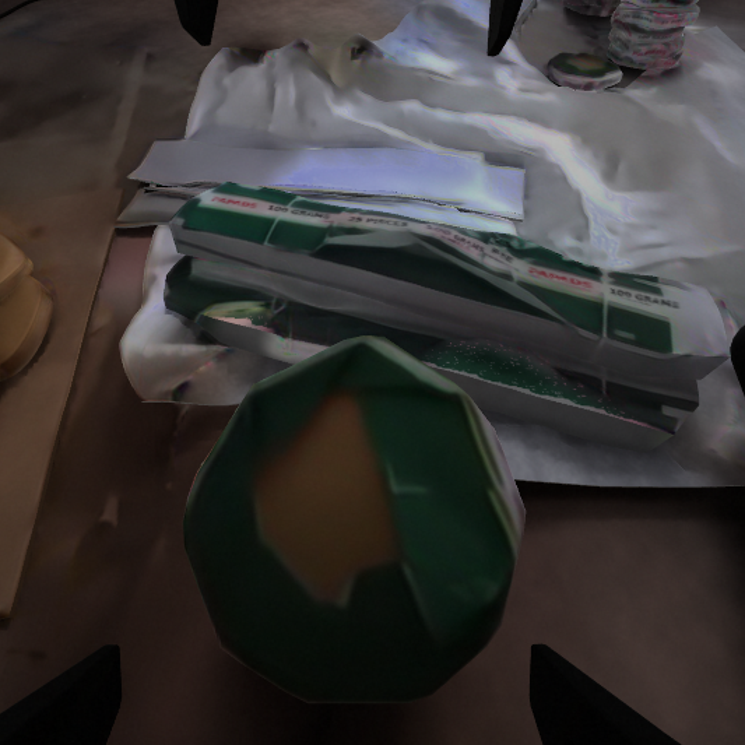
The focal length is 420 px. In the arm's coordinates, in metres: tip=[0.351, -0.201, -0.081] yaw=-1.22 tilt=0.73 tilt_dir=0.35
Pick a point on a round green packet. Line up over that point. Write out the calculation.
Round green packet: at (413, 510)
Spot straight below the gripper: (326, 668)
Gap right in the picture ~ 0.023 m
Gap up in the picture ~ 0.034 m
Picture right, in the arm's axes = (cos(yaw), sin(yaw)) = (cos(-1.22), sin(-1.22)) = (0.344, -0.939)
Picture up, in the arm's axes = (-sin(yaw), cos(yaw)) = (0.939, 0.344)
Move = gap right * picture right + gap up * picture up = 0.023 * (0.344, -0.939) + 0.034 * (0.939, 0.344) = (0.040, -0.010) m
New position = tip + move = (0.351, -0.201) + (0.040, -0.010) = (0.391, -0.211) m
Distance to move = sqrt(0.040**2 + (-0.010)**2) = 0.041 m
Lined up already (within 0.02 m)? 0.041 >= 0.02, so no
